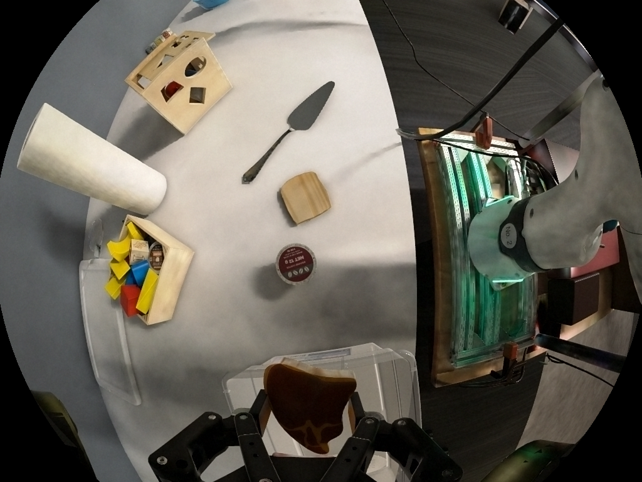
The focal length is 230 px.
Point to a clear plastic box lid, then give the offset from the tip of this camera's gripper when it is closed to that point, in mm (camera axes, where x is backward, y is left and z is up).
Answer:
[118,371], offset (-151, 445, -170)

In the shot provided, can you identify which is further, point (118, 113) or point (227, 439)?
point (118, 113)

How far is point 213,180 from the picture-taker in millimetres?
338

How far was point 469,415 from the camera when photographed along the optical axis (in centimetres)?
112.0

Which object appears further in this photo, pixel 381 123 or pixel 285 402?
pixel 381 123

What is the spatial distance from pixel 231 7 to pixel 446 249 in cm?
102.5

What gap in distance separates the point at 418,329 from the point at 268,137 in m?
1.376

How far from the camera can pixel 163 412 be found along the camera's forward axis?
11.44 inches

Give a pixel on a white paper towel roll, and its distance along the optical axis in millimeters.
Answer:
[144, 187], 289 millimeters

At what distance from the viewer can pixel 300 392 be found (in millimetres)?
133

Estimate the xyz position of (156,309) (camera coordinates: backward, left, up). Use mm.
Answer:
(-267, 249, -103)

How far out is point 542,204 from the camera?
186mm

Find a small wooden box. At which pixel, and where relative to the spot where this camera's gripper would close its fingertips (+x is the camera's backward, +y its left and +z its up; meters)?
[176, 253], offset (-0.134, 0.200, 0.106)

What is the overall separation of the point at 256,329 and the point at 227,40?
694 millimetres

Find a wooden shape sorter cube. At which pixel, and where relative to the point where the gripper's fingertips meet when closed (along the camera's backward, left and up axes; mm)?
(174,109), offset (-149, 252, 358)

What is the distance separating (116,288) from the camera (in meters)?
0.255

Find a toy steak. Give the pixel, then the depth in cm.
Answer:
(288,388), 13.4 cm

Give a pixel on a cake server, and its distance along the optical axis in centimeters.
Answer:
(306,114), 33.2 centimeters

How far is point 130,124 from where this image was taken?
389 millimetres

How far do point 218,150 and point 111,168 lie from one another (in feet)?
0.618

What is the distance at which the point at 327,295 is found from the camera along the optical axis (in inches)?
11.88

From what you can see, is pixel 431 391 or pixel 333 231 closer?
pixel 333 231

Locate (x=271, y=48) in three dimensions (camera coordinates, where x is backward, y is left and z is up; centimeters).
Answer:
(-37.7, 11.4, 44.5)
